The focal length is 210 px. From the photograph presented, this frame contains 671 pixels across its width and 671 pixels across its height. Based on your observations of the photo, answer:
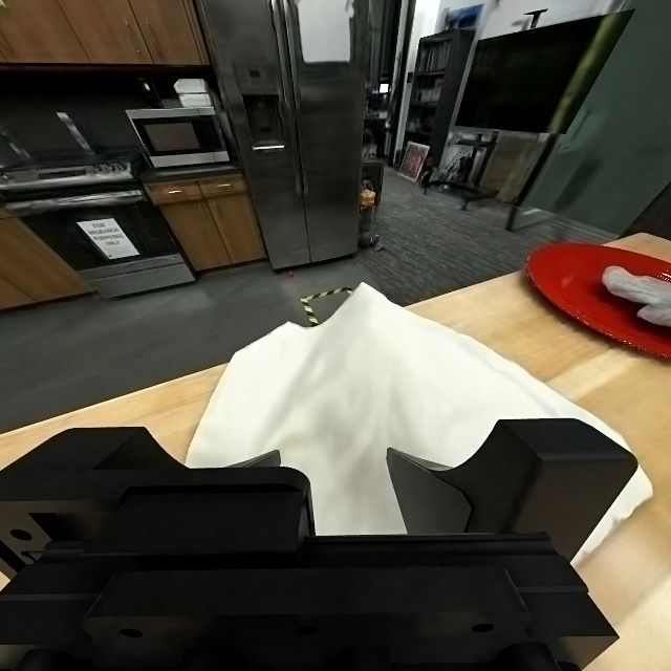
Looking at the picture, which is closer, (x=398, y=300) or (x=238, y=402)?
(x=238, y=402)

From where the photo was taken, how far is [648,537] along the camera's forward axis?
15.6cm

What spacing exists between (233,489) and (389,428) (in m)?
0.160

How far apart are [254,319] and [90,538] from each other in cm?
186.1

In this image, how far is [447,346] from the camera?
0.207 m

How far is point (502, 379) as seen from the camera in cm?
19.5

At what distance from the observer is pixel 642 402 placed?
221 millimetres

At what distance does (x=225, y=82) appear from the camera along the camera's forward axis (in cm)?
121.4

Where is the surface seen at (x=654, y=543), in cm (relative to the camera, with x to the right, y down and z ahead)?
(23.2, 15.1, 15.4)

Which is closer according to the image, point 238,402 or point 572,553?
point 572,553

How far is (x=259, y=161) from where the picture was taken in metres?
1.505

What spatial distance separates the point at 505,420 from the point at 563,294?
439mm

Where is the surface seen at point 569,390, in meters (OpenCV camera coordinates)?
(0.256, 0.060, 0.232)

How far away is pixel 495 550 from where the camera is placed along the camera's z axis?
0.033 m

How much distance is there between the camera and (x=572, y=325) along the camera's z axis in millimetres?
293

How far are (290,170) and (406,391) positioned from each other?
1.962 metres

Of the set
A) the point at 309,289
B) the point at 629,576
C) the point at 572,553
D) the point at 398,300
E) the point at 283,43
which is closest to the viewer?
the point at 572,553

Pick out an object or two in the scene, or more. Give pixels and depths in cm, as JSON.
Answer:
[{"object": "grey cloth", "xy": [612, 281], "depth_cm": 31.1}]
